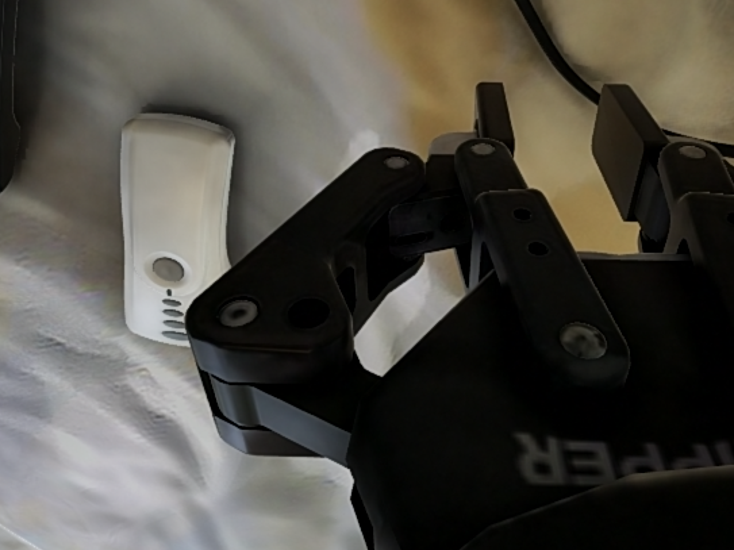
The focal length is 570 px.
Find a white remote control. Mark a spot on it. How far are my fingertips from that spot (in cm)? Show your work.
Where the fingertips would meet: at (547, 114), depth: about 16.5 cm
White remote control: at (180, 216), depth: about 26.0 cm
Forward = object depth - fingertip depth = 26.0 - 16.5 = 9.5 cm
Right of the fingertips: about -14.5 cm
Down from the fingertips: about 3.4 cm
Straight-line distance = sqrt(forward^2 + right^2 + down^2) = sqrt(9.5^2 + (-14.5)^2 + 3.4^2) = 17.7 cm
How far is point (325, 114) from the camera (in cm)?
26.3
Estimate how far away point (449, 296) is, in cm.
30.8
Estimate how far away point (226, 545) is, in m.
0.464
